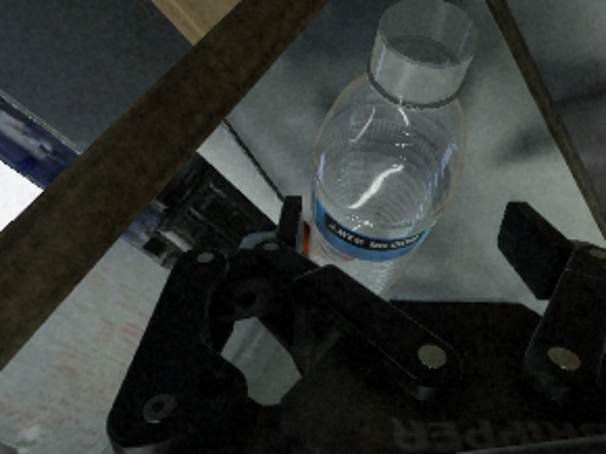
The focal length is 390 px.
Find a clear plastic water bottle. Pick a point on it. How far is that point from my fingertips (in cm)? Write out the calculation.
Where the fingertips would meet: pixel (401, 204), depth ≈ 17.1 cm
Clear plastic water bottle: pixel (417, 115), depth ≈ 12.5 cm
Forward = object depth - fingertip depth = 12.5 - 17.1 = -4.6 cm
Right of the fingertips ≈ -0.3 cm
Down from the fingertips ≈ -2.7 cm
Straight-line distance = sqrt(forward^2 + right^2 + down^2) = sqrt((-4.6)^2 + (-0.3)^2 + (-2.7)^2) = 5.3 cm
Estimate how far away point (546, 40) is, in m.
0.416
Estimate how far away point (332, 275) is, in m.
0.096
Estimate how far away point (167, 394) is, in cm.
7.0
